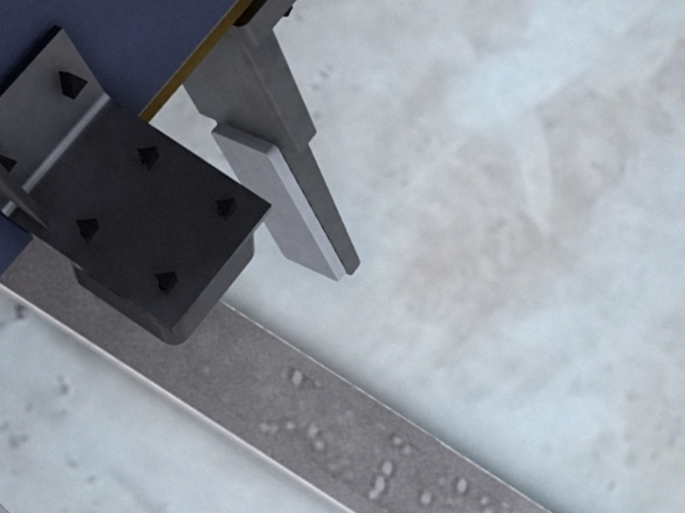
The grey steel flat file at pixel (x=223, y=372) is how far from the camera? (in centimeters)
41.0 centimeters

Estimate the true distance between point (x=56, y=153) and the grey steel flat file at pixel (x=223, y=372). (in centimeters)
14.1 centimeters

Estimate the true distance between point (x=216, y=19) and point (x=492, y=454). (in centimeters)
15.6 centimeters

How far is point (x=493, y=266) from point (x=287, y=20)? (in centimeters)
8.8 centimeters

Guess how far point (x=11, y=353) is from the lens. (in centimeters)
41.4 centimeters

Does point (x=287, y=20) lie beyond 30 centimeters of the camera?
yep

